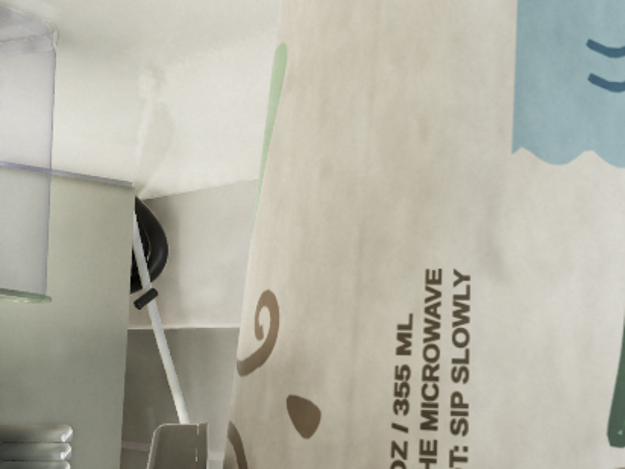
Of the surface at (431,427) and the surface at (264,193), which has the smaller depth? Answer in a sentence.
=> It looks like the surface at (431,427) is nearer.
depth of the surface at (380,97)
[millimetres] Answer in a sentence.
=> It's roughly 134 mm from the lens.
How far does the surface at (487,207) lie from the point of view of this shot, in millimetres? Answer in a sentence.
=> It's roughly 127 mm from the lens.
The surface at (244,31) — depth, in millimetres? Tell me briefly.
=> Close to 482 mm.
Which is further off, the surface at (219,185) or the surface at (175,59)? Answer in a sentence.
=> The farther one is the surface at (219,185).
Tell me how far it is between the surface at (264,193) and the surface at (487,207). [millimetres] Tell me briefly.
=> Best guess: 35 mm.
